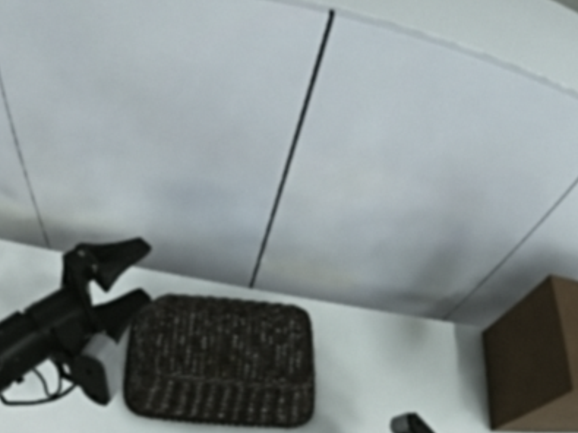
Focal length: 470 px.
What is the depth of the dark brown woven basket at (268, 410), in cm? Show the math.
True size ≈ 19.4 cm
Edge pixels: (216, 425), (226, 296)
Size in the image = sqrt((226 - 216)^2 + (425 - 296)^2) = 129 px
Distance = focal length * true size / size in the image = 470 * 19.4 / 129 = 70.7 cm
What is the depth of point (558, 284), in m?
0.640
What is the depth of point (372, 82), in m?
0.524
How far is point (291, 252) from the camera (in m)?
0.825
